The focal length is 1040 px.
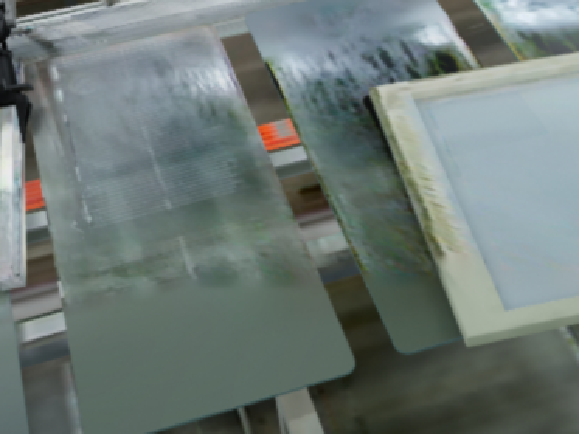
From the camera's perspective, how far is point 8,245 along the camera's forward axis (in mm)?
1721

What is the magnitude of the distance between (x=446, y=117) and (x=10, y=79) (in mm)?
787

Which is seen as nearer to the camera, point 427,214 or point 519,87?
point 427,214

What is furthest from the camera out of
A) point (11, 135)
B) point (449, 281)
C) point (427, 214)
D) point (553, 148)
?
point (11, 135)

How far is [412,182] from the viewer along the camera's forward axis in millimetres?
1745

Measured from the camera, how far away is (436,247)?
1634mm

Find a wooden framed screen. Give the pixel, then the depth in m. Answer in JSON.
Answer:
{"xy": [530, 245], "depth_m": 1.644}

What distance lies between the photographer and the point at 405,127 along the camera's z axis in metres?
1.84

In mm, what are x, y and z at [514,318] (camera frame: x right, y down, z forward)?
(332, 150, 1520)

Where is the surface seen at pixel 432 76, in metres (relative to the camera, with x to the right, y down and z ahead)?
(0.268, -0.264, 1.944)

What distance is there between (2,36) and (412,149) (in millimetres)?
774

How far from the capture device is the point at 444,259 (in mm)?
1614

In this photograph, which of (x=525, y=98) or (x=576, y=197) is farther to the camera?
(x=525, y=98)

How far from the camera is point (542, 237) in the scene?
165.3 centimetres

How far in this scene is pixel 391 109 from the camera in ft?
6.18

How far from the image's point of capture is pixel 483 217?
5.566ft

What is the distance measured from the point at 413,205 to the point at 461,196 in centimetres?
8.6

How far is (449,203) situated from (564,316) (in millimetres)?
289
